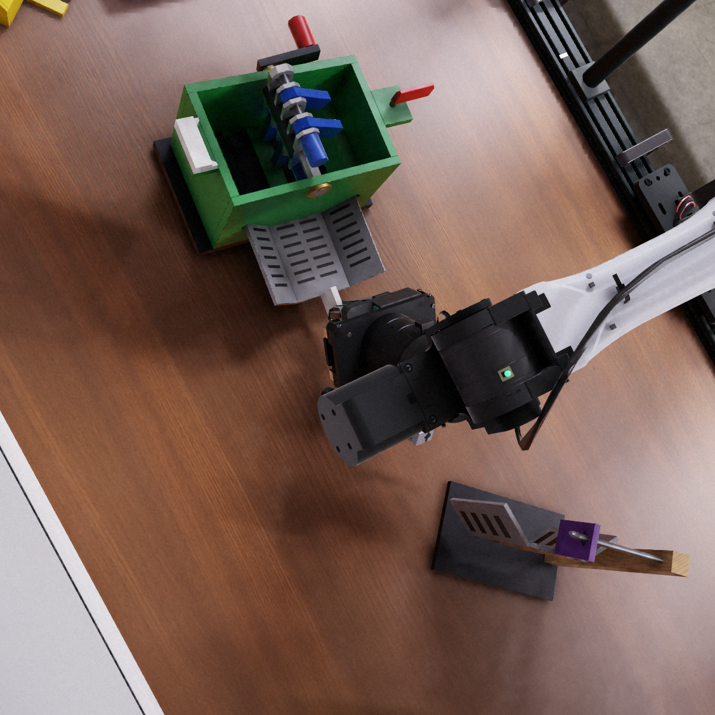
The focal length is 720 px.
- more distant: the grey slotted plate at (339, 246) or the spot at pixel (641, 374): the spot at pixel (641, 374)
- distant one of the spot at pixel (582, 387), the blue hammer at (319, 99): the spot at pixel (582, 387)
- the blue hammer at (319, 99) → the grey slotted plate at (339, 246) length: 0.15 metres
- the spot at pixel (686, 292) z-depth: 0.47 metres
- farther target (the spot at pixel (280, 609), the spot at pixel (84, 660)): the spot at pixel (280, 609)
